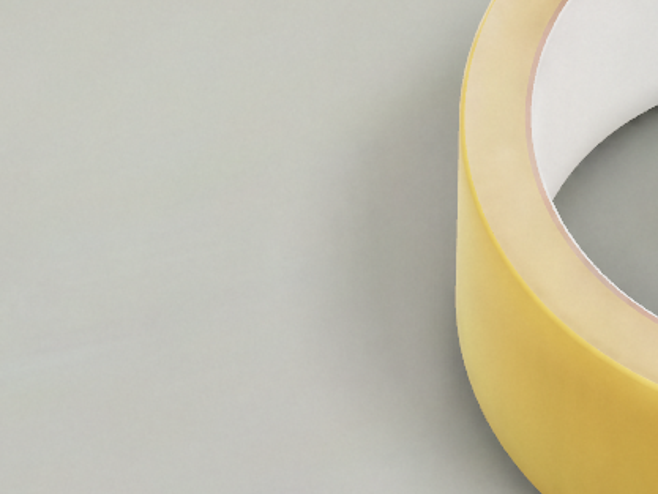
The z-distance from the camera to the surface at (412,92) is 55.2 centimeters.
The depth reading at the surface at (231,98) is 55.2 centimeters.
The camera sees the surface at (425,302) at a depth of 53.1 centimeters.
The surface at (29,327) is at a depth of 53.0 centimeters.
